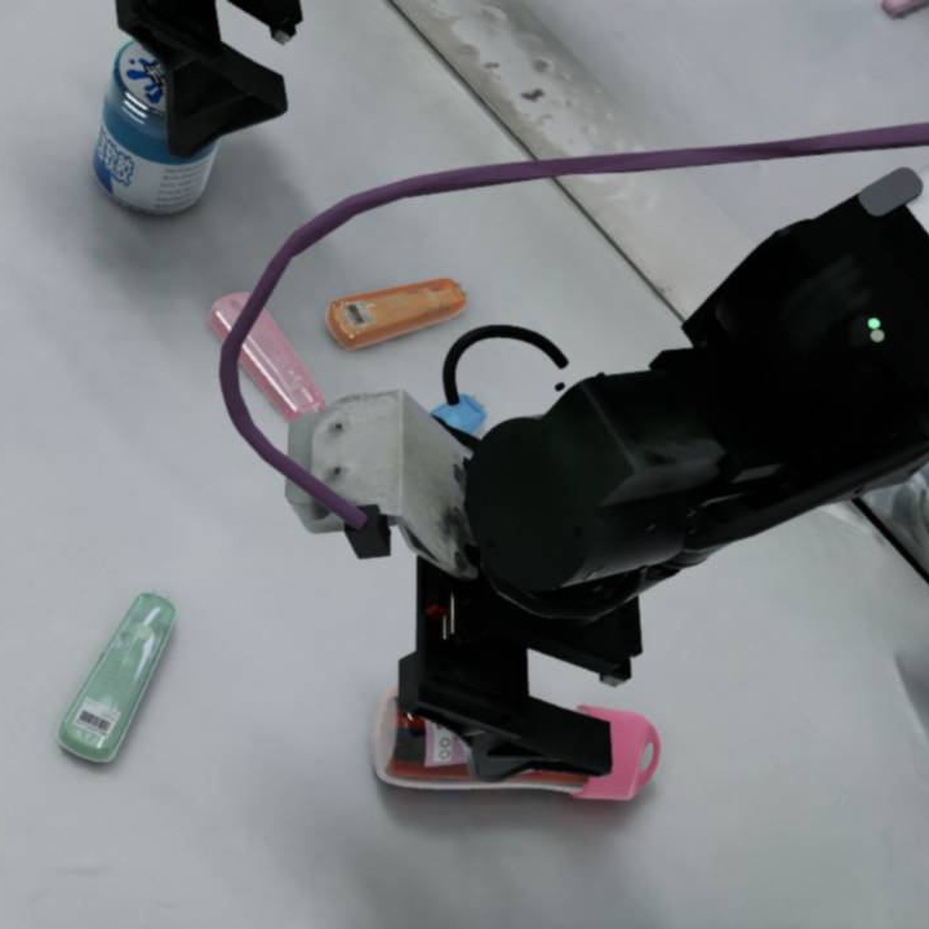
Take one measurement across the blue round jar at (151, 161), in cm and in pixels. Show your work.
Physical size ≈ 6.5 cm
Edges: (97, 136), (204, 186)
Apparent size = √((204 − 97)² + (186 − 136)²) = 118 px
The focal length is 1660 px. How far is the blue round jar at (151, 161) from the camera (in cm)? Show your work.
Depth = focal length × physical size / apparent size = 1660 × 6.5 / 118 = 91.4 cm
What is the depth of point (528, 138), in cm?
106.3
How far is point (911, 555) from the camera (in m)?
0.98
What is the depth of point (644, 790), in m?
0.83
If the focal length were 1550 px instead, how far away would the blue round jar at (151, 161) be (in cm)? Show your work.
Depth = focal length × physical size / apparent size = 1550 × 6.5 / 118 = 85.4 cm
